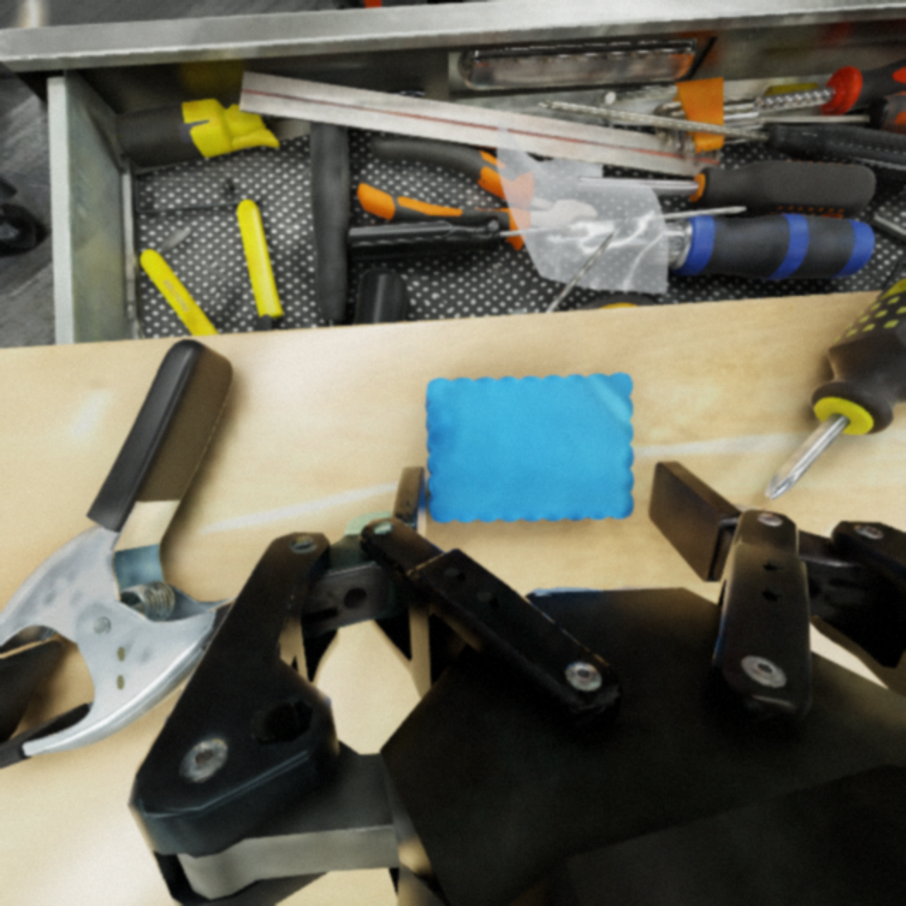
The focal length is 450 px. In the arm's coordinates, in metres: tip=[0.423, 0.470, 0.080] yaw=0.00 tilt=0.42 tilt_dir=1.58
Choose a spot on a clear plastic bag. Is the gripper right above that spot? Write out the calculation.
Clear plastic bag: pixel (557, 200)
Where the gripper would land: (530, 479)
Gap right in the picture ≈ 0.039 m
Gap up in the picture ≈ 0.168 m
Picture right, in the arm's axes = (cos(yaw), sin(yaw)) = (cos(0.00), sin(0.00)) = (1.000, 0.000)
Picture up, in the arm's axes = (-sin(yaw), cos(yaw)) = (0.000, 1.000)
Move = gap right × picture right + gap up × picture up = 0.039 × (1.000, 0.000) + 0.168 × (0.000, 1.000) = (0.039, 0.168) m
Target = tip + move = (0.423, 0.470) + (0.039, 0.168) = (0.462, 0.638) m
Distance to move = √(0.039² + 0.168²) = 0.172 m
Lined up (within 0.02 m)? 0.172 ≥ 0.02, so no
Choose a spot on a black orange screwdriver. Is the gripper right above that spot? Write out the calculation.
Black orange screwdriver: pixel (784, 183)
Where the gripper would land: (530, 479)
Gap right in the picture ≈ 0.174 m
Gap up in the picture ≈ 0.172 m
Picture right, in the arm's axes = (cos(yaw), sin(yaw)) = (cos(0.00), sin(0.00)) = (1.000, 0.000)
Picture up, in the arm's axes = (-sin(yaw), cos(yaw)) = (0.000, 1.000)
Move = gap right × picture right + gap up × picture up = 0.174 × (1.000, 0.000) + 0.172 × (0.000, 1.000) = (0.174, 0.172) m
Target = tip + move = (0.423, 0.470) + (0.174, 0.172) = (0.597, 0.642) m
Distance to move = √(0.174² + 0.172²) = 0.245 m
Lined up (within 0.02 m)? 0.245 ≥ 0.02, so no
